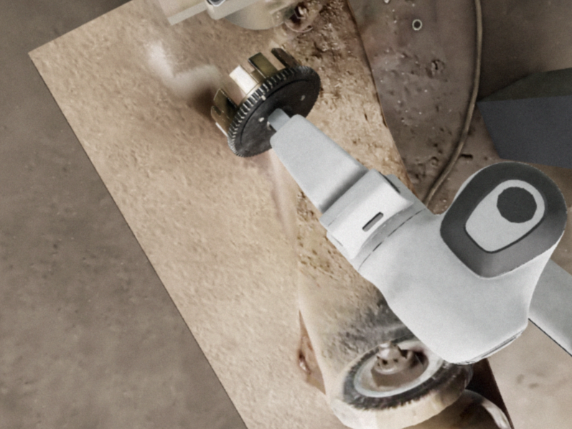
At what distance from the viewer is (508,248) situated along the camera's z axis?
447mm

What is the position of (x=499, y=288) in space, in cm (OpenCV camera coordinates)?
(17.8, 6.2, 45.8)

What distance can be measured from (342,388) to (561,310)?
11.41 inches

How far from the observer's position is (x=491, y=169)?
1.575ft

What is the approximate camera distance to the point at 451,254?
1.534 feet

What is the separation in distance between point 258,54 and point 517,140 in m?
0.774

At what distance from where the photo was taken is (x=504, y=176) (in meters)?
0.466

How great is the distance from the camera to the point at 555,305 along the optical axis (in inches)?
21.52

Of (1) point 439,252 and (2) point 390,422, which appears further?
(2) point 390,422

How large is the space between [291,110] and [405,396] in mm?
346

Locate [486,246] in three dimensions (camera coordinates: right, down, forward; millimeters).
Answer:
(164, 26, 452)

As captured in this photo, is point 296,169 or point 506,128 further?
point 506,128

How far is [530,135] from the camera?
1.065m

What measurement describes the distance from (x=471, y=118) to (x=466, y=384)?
74.1cm

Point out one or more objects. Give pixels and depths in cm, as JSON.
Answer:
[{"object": "long thin cable", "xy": [473, 100], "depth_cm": 121.4}, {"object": "toothed clutch basket", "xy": [283, 91], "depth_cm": 53.3}]

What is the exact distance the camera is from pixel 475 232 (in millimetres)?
456

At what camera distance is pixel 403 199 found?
47.4cm

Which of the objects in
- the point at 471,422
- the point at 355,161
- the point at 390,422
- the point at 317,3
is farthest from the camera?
the point at 317,3
